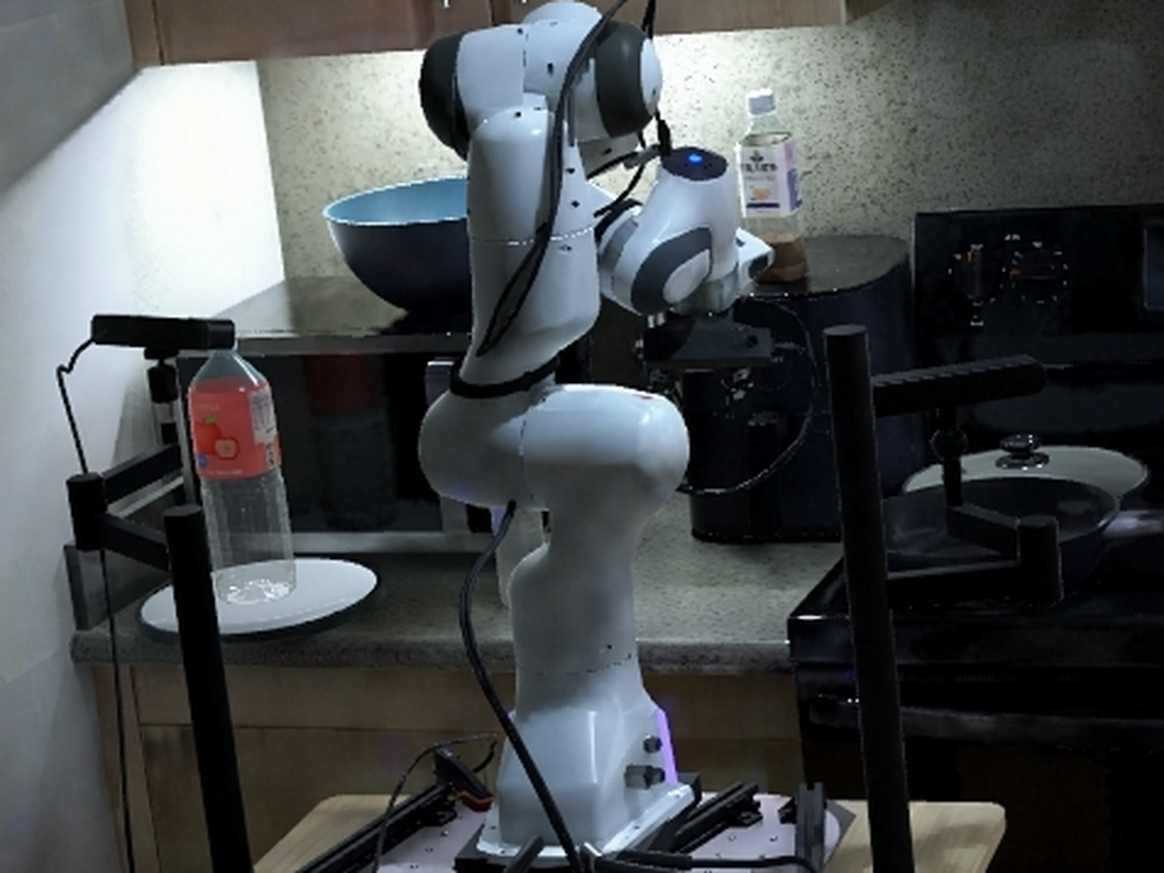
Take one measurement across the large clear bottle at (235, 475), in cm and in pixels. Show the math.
Actual span ≈ 8.8 cm
Edge pixels: (200, 481), (281, 469)
Apparent span = √((281 − 200)² + (481 − 469)²) = 82 px
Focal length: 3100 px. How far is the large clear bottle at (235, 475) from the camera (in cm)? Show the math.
Distance = focal length × actual span / apparent span = 3100 × 8.8 / 82 = 332.7 cm
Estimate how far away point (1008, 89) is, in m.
3.564
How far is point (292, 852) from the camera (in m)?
2.908
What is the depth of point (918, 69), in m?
3.593
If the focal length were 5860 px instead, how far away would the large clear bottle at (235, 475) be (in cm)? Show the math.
Distance = focal length × actual span / apparent span = 5860 × 8.8 / 82 = 628.9 cm
